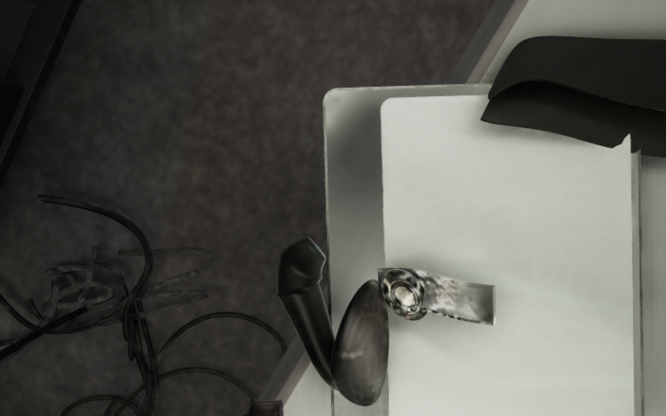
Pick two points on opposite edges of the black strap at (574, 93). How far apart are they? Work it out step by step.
Actual size ≈ 2.1 cm
Endpoints: (573, 137), (576, 37)
Apparent size = √((576 − 573)² + (137 − 37)²) = 100 px
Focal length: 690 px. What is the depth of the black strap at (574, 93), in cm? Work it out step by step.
Distance from the camera = focal length × actual size ÷ apparent size = 690 × 2.1 ÷ 100 = 14.5 cm
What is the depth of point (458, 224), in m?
0.151
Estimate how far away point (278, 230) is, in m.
0.915
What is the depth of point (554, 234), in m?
0.151
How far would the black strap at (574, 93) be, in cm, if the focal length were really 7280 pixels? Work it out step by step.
Distance from the camera = focal length × actual size ÷ apparent size = 7280 × 2.1 ÷ 100 = 152.9 cm
